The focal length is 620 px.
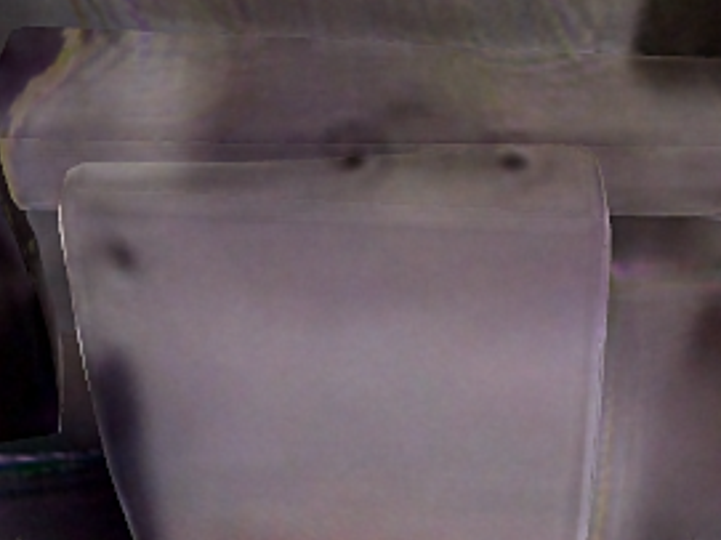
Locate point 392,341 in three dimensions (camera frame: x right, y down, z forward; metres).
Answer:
(0.005, 0.008, 0.078)

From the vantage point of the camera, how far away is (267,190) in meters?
0.075

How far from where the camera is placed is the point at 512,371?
76mm

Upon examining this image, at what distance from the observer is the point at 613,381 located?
103 mm

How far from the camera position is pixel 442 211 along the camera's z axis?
0.071 metres

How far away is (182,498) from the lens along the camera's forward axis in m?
0.095

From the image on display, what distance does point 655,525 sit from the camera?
119 millimetres

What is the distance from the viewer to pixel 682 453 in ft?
0.359

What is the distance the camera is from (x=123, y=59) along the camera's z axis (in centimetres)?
8.3

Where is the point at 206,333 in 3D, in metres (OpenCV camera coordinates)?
(-0.018, 0.007, 0.083)

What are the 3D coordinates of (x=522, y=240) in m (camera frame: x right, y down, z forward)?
(0.019, -0.004, 0.069)

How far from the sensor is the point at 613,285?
96mm
